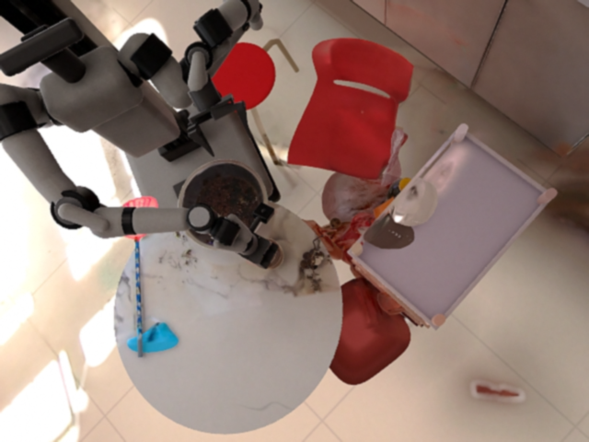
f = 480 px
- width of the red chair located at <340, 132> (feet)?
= 1.0
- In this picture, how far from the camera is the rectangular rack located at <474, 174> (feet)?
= 3.9
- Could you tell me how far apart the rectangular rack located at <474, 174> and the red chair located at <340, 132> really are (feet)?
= 2.1
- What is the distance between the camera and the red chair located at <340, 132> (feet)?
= 5.6
